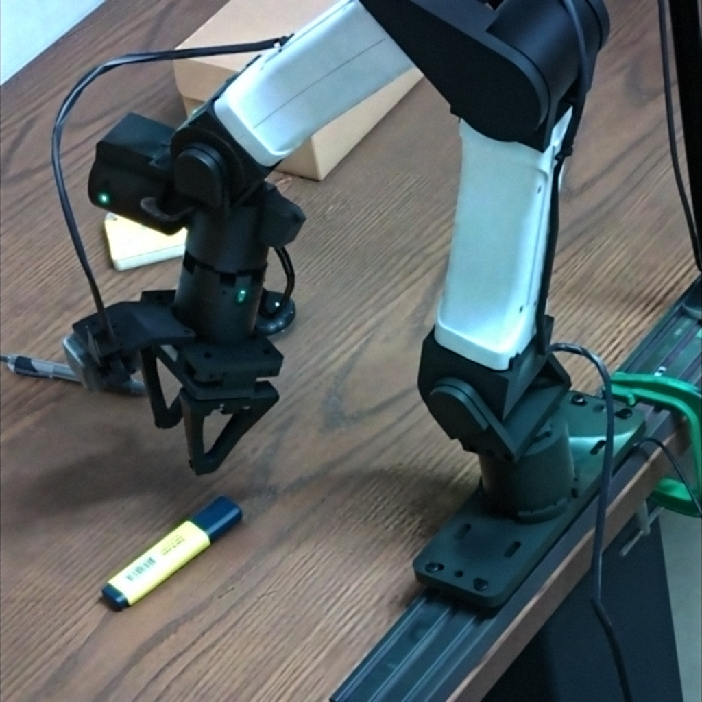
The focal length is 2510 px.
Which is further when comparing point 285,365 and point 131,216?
point 285,365

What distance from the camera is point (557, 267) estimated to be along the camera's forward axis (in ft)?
6.423

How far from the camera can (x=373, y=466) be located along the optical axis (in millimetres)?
1815

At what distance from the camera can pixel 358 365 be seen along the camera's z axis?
6.254ft

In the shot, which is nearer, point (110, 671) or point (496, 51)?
point (496, 51)

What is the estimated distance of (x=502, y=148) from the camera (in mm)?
1470

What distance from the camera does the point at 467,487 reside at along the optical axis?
178.0 cm

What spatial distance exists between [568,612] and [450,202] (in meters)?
0.372

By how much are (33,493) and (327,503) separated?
0.227 metres

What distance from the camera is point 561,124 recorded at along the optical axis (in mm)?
1480

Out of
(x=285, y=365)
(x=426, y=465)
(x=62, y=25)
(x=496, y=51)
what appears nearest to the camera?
(x=496, y=51)

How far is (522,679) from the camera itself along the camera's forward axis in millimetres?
2181

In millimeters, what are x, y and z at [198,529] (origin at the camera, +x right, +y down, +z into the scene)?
(-108, 126, 1774)

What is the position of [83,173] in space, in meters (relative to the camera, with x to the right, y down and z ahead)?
(-0.232, -0.153, 2.175)

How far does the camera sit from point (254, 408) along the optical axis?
67.39 inches

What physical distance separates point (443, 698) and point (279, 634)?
138mm

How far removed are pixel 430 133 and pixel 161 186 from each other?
50.1 centimetres
